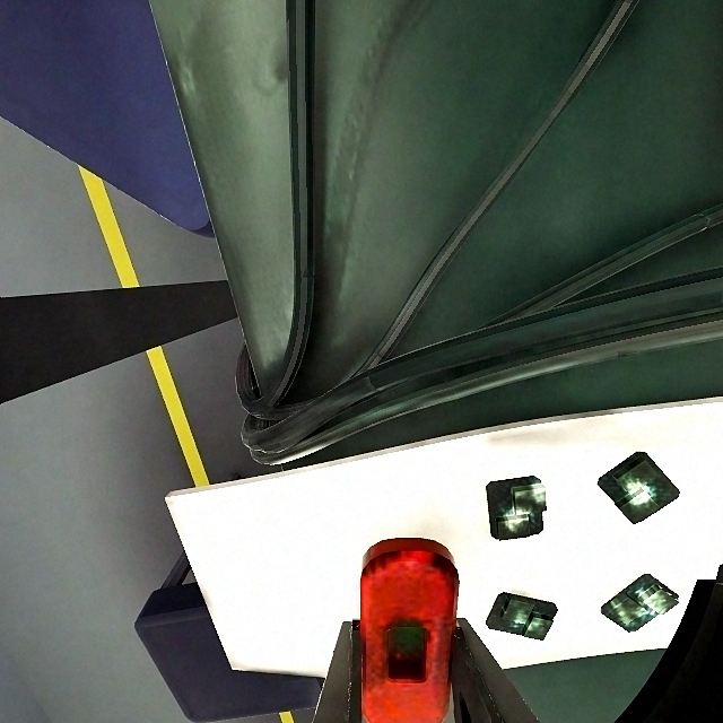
Q1. fingertips—the circuit board located at <514, 607> distance? Tell me briefly.
A1. About 0.041 meters from the circuit board located at <514, 607>.

